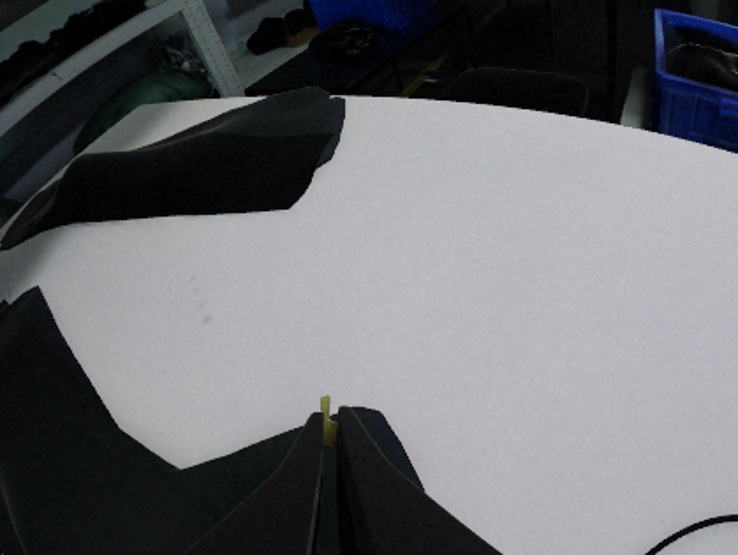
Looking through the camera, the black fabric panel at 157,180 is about 0.384 metres away.
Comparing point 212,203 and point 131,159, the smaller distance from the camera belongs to point 212,203.
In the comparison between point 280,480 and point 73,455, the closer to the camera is point 280,480.
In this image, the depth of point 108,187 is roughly 0.415 metres.
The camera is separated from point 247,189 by 0.366 metres.
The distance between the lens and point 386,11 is 1.259 metres.
